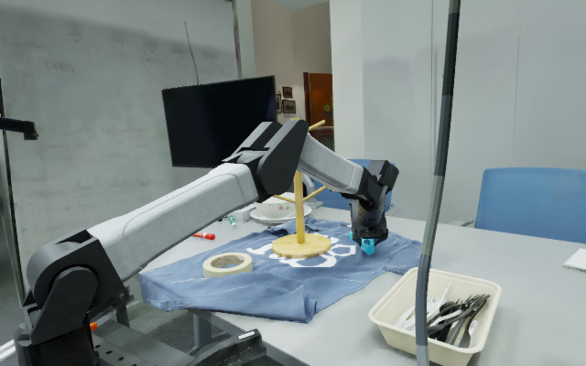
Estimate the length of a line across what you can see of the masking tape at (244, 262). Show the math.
Physical size ≈ 11.0 cm
Edge pixels: (203, 268), (251, 259)
Size in the image = √((251 − 203)² + (268 − 259)²) = 49 px
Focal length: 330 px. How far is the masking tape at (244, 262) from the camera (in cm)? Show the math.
Depth = focal length × physical size / size in the image = 330 × 11.0 / 49 = 74.1 cm
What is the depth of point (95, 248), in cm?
32.4
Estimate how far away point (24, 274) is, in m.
1.39
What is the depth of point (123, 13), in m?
1.64
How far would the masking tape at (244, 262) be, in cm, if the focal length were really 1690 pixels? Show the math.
Depth = focal length × physical size / size in the image = 1690 × 11.0 / 49 = 379.4 cm
